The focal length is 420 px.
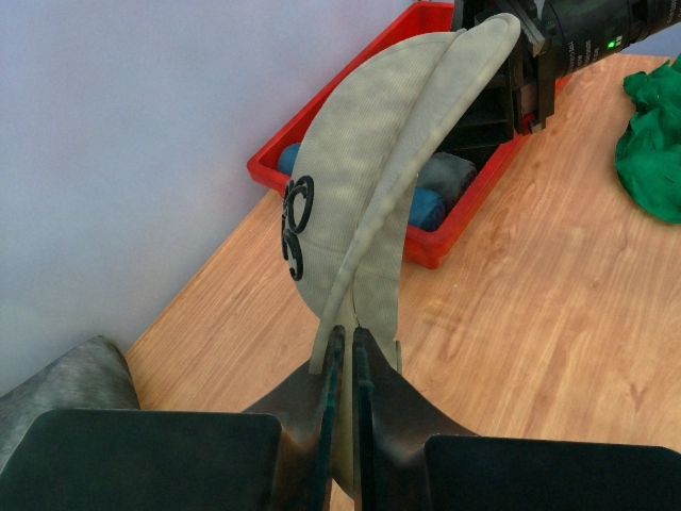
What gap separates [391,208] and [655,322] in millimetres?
424

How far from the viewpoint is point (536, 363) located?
39.4 centimetres

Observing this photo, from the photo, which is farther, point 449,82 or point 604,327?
point 604,327

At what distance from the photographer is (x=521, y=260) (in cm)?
46.2

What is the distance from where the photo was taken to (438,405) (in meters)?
0.393

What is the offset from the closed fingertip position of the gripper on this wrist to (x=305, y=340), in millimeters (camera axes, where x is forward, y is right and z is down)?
(328, -42, 72)

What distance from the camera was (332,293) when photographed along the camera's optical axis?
0.089 meters

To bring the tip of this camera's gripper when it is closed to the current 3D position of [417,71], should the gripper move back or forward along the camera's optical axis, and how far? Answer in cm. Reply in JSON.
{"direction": "forward", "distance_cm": 2.7}

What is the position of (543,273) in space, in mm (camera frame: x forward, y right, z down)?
(446, 218, 19)

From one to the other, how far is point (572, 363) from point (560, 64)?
0.870 feet

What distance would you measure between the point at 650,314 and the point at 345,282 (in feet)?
1.405

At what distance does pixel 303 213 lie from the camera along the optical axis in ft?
0.552

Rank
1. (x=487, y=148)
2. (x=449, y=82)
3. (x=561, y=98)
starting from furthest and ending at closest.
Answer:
1. (x=561, y=98)
2. (x=487, y=148)
3. (x=449, y=82)

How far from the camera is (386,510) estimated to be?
0.191ft

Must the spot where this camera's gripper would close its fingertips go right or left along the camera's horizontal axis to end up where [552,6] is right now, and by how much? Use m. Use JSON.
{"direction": "right", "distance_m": 0.124}

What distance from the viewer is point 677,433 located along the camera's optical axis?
33.6 centimetres

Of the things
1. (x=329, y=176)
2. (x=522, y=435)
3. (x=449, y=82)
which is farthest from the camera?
(x=522, y=435)

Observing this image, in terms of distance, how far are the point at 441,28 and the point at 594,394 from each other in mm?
602

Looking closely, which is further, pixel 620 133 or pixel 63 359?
pixel 620 133

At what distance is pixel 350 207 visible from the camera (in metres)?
0.160

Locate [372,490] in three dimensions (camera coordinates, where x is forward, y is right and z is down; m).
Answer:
(0.076, 0.006, 0.043)

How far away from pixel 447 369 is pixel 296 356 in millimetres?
162

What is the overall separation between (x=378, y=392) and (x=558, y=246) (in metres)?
0.442

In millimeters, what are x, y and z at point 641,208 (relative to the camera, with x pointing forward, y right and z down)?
(463, 336, -53)

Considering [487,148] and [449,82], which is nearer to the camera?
[449,82]

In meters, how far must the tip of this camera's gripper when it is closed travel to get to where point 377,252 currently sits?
0.219

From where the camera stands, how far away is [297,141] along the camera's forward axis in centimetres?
58.9
